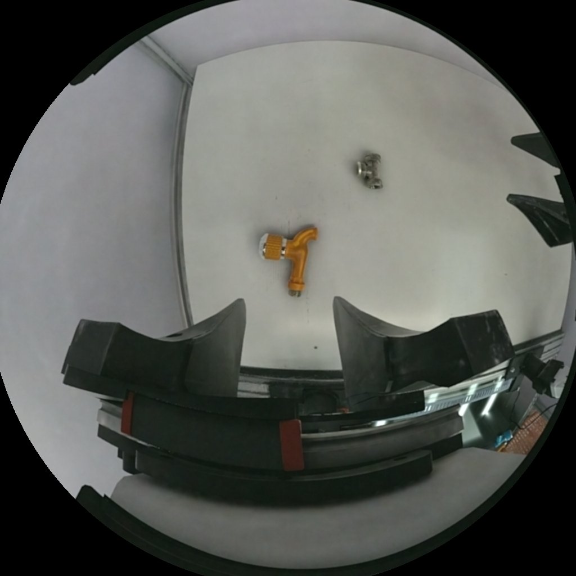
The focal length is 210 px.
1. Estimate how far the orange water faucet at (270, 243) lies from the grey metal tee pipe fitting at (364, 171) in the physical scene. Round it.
I get 7 inches.
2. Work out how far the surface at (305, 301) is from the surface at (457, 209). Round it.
That's roughly 13 inches.
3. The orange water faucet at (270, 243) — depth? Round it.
It's 11 inches away.
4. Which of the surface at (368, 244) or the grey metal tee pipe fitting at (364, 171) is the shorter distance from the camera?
the grey metal tee pipe fitting at (364, 171)
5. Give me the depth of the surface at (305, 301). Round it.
I'd estimate 13 inches.
